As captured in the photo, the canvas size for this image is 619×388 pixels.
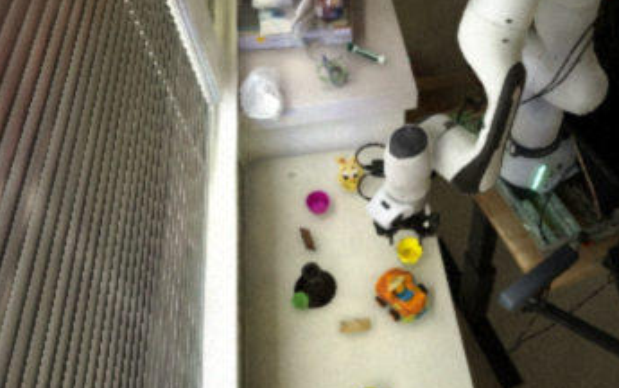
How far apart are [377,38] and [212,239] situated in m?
0.705

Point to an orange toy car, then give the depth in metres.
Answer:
[402,288], 1.204 metres

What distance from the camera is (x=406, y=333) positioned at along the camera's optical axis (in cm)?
119.8

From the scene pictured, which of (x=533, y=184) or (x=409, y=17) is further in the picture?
(x=409, y=17)

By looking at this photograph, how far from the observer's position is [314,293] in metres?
1.261

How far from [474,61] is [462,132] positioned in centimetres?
14.7

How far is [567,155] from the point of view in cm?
135.0

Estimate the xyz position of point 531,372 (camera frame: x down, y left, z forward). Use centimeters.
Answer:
(62.9, -78.3, 193.9)

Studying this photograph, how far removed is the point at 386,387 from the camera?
1.140m

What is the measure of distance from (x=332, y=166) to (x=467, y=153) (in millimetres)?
545

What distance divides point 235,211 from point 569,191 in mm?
851

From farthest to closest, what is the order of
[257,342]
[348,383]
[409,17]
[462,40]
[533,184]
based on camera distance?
[409,17] → [533,184] → [257,342] → [348,383] → [462,40]

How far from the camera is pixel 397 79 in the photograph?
134.1 centimetres

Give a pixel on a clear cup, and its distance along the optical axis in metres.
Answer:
[327,47], 1.323 metres

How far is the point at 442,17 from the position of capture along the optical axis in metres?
2.448

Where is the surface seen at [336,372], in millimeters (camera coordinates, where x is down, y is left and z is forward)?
(367, -57, 1172)

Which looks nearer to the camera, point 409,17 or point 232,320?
point 232,320

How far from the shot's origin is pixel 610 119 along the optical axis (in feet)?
4.194

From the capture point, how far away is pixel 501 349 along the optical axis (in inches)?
77.21
